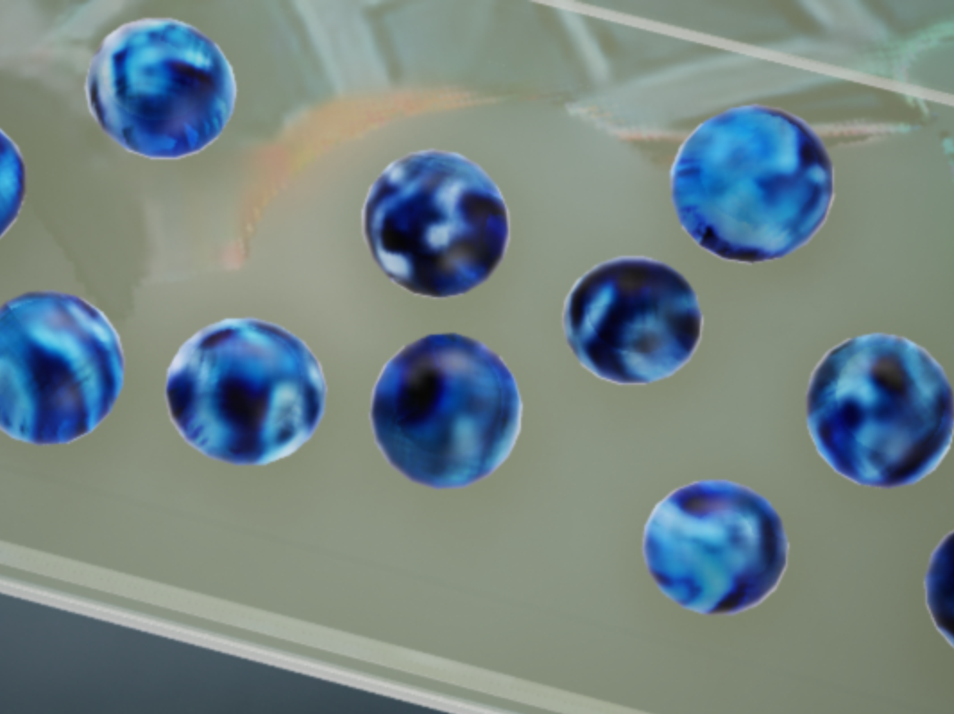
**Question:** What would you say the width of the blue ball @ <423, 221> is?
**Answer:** 27 millimeters

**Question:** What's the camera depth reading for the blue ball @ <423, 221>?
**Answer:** 349 millimeters

